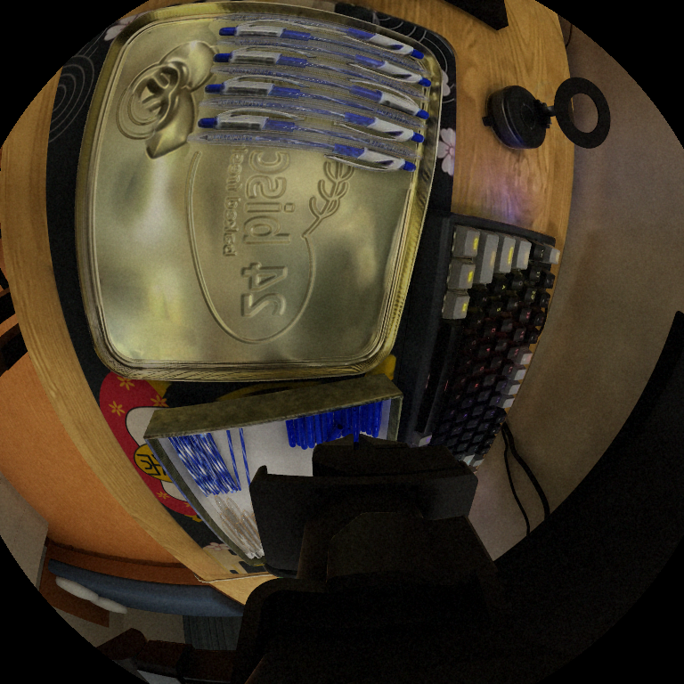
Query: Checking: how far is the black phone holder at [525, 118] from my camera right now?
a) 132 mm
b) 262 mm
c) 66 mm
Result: a)
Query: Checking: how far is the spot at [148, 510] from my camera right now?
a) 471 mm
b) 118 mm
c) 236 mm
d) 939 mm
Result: c)
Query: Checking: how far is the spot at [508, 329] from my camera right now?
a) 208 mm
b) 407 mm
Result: a)
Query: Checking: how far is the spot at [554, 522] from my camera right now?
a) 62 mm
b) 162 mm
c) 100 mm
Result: b)
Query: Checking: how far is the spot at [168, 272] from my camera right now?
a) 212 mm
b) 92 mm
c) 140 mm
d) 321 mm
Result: c)
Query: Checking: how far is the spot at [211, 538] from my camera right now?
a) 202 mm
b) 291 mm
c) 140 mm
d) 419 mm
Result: b)
